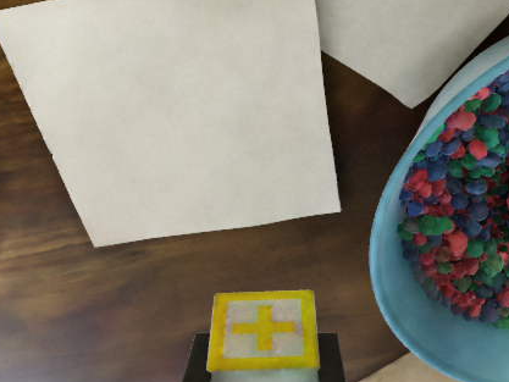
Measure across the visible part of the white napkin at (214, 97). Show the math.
Physical span ≈ 12.1 cm
Edge pixels: (39, 126), (323, 80)
Apparent span = √((323 - 39)² + (126 - 80)²) = 288 px
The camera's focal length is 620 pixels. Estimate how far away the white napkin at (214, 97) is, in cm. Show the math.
Depth = focal length · physical span / apparent span = 620 · 12.1 / 288 = 26.0 cm
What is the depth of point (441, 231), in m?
0.242
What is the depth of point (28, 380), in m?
0.359
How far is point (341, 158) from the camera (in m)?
0.277
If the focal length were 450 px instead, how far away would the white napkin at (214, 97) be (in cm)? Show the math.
Depth = focal length · physical span / apparent span = 450 · 12.1 / 288 = 18.9 cm
